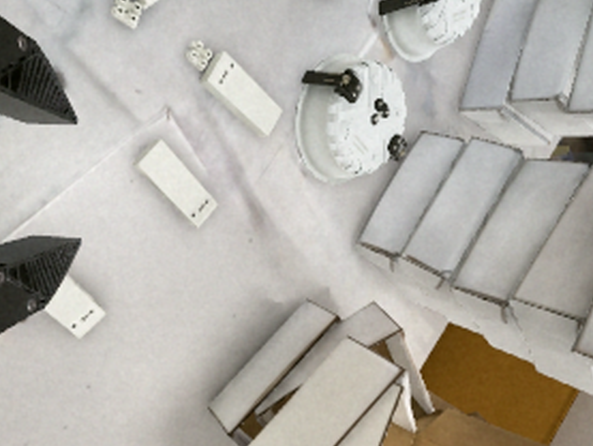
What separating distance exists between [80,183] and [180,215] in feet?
0.368

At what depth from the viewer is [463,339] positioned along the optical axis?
0.869 metres

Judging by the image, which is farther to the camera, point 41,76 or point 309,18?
point 309,18

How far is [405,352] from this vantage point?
0.479 metres

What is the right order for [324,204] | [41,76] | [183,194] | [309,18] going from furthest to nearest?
[324,204] → [309,18] → [183,194] → [41,76]

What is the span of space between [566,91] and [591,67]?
1.32 inches

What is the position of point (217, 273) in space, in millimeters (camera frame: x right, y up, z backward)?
(-105, -62, -429)

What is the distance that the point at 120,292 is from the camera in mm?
346

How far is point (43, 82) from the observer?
0.127 m

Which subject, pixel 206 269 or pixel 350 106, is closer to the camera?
pixel 206 269

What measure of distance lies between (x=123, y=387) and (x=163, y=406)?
6.7 cm

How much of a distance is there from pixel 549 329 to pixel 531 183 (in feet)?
0.599

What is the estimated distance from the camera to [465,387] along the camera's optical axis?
80.9cm

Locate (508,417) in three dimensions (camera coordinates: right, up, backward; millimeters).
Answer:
(344, -346, -754)

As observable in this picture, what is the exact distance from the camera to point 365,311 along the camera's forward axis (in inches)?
19.47

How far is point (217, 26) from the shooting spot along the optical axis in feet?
1.219

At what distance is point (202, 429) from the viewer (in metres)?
0.460

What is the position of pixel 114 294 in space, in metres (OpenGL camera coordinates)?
(-0.196, -0.076, -0.342)

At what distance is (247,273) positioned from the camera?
0.462m

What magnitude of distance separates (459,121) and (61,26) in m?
0.630

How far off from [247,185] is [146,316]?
0.192 meters

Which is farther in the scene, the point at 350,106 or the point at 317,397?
the point at 350,106

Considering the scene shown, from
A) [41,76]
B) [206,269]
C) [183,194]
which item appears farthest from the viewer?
[206,269]
